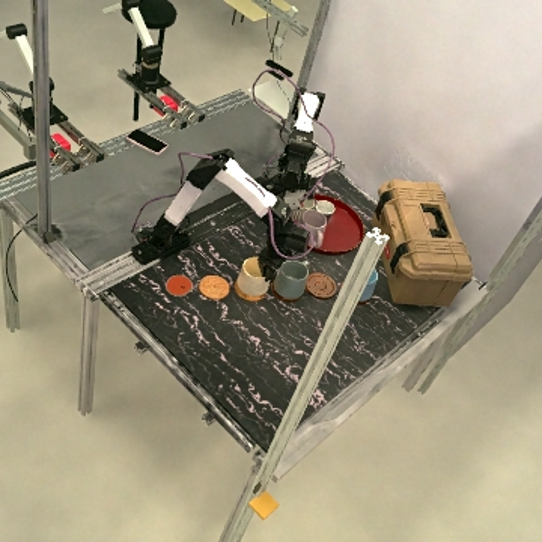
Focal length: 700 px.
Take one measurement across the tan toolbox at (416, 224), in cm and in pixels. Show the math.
Real size ≈ 46.3 cm
Edges: (405, 180), (438, 306)
Size in the image = √((438 − 405)² + (306 − 180)²) = 130 px
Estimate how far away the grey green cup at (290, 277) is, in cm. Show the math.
Real size ≈ 12.8 cm
Edges: (287, 297), (294, 260)
Size in the image = √((294 − 287)² + (297 − 260)²) = 38 px
Depth = focal length × real size ÷ size in the image = 700 × 12.8 ÷ 38 = 235.8 cm
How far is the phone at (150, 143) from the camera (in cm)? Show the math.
Real size ≈ 15.3 cm
Edges: (129, 133), (163, 150)
Size in the image = √((163 − 129)² + (150 − 133)²) = 38 px
Depth = focal length × real size ÷ size in the image = 700 × 15.3 ÷ 38 = 281.8 cm
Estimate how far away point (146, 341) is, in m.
2.065
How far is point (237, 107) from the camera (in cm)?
295.7
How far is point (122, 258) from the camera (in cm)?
226.2
